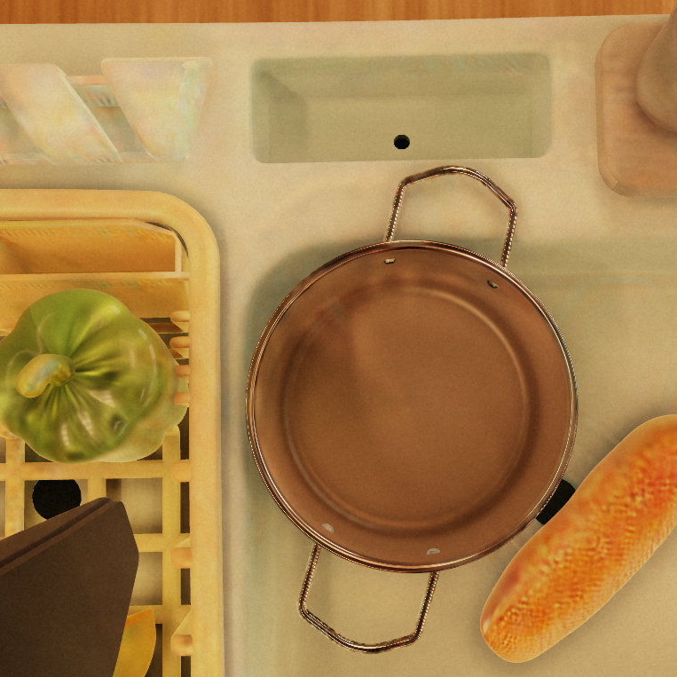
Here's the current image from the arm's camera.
Query: left or right of the jaws: the orange brown bread roll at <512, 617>
Result: It's right for the orange brown bread roll.
Query: What lateral offset separates the metal pot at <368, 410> from the gripper's fingertips?
Result: Looks like 14 mm to the left.
Query: What distance lies between point <640, 28> and the tips of the gripper?
Result: Roughly 230 mm.
Query: Point <611, 618> within 200 mm of the fingers' ends?
Result: no
Query: Project the fingertip-to-metal pot vector onto the approach axis: how long is it?
Result: That'd be 170 mm.
Query: Must the end effector translate rightward to align with point <51, 200>?
Result: no
